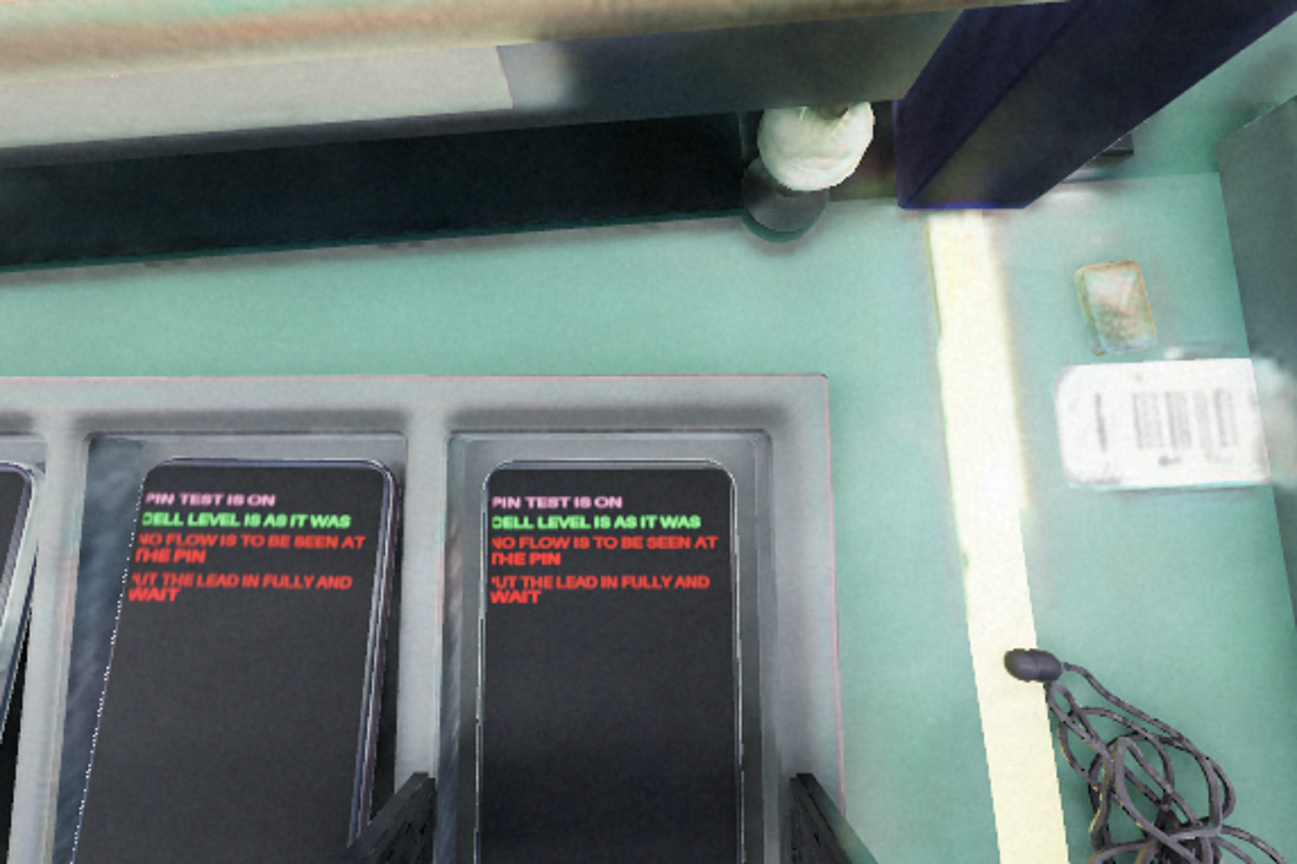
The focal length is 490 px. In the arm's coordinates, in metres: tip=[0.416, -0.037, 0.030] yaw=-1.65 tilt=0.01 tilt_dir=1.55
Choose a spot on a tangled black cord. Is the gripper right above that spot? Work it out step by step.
Tangled black cord: at (1039, 661)
Spot straight below the gripper: (613, 802)
Gap right in the picture ~ 0.123 m
Gap up in the picture ~ 0.036 m
Picture right, in the arm's axes = (cos(yaw), sin(yaw)) = (cos(-1.65), sin(-1.65)) = (-0.079, -0.997)
Picture up, in the arm's axes = (-sin(yaw), cos(yaw)) = (0.997, -0.079)
Move = gap right * picture right + gap up * picture up = 0.123 * (-0.079, -0.997) + 0.036 * (0.997, -0.079) = (0.026, -0.125) m
Goal = tip + move = (0.416, -0.037) + (0.026, -0.125) = (0.442, -0.162) m
Length of the move = sqrt(0.026**2 + (-0.125)**2) = 0.128 m
Lined up (within 0.02 m)? 0.128 >= 0.02, so no
